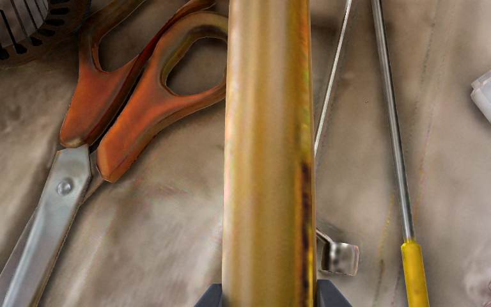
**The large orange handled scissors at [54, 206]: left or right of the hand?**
left

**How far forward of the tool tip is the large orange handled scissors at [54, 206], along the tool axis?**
approximately 111mm

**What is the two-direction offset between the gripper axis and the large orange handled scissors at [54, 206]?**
left by 107mm / down by 47mm

